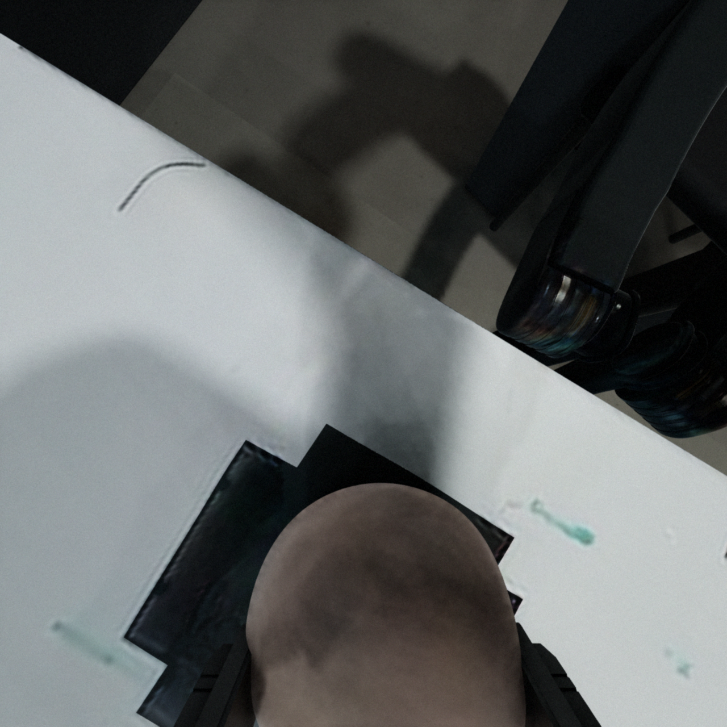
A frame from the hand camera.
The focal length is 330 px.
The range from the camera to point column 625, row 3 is 44 centimetres.
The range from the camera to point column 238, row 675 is 9 centimetres.
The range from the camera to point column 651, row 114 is 36 centimetres.
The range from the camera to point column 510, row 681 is 9 centimetres.
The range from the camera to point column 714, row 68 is 36 centimetres.
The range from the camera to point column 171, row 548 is 15 centimetres.
